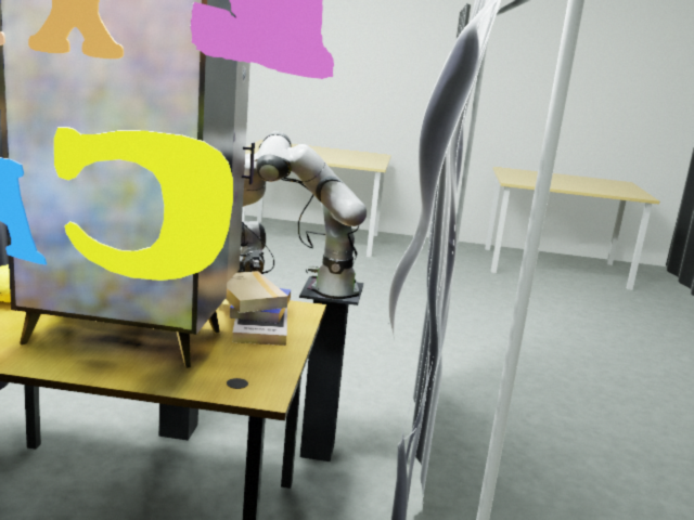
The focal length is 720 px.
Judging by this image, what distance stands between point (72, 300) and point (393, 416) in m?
1.809

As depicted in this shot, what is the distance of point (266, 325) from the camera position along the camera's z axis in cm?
234.1

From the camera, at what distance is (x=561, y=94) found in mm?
1211

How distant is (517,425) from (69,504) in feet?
6.621

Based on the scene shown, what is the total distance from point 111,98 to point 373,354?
251.2cm

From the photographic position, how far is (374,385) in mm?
3701

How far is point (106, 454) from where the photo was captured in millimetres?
2894

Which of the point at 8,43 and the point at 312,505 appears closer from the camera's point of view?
the point at 8,43

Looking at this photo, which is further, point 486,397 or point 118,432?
point 486,397

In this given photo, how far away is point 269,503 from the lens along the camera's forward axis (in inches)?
106.15

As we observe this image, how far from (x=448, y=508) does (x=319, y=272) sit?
41.06 inches

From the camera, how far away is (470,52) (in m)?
1.614

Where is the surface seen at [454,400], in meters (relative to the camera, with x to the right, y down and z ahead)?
(0.547, 0.712, 3.626)

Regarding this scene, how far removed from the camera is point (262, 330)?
7.535ft

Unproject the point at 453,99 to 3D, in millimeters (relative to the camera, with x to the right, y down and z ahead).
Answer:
(249, -375, 1665)

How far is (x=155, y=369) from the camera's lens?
6.722 feet
